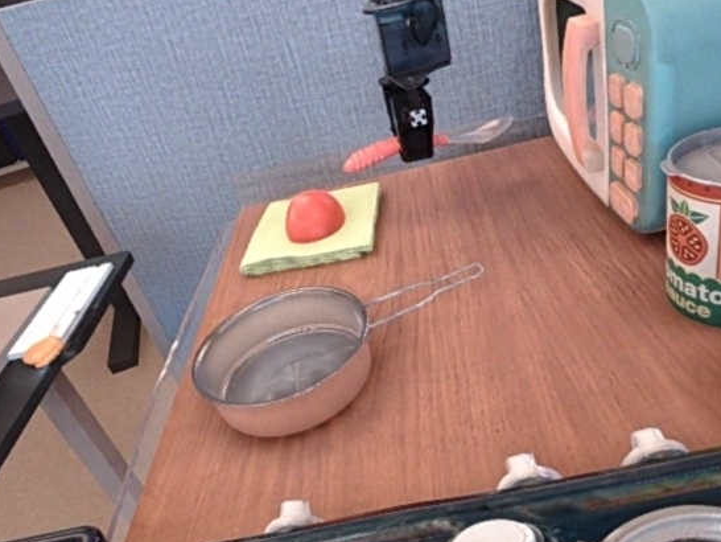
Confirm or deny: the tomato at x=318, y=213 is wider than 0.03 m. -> Yep.
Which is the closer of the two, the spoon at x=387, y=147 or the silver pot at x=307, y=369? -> silver pot
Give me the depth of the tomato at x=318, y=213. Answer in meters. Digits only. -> 0.476
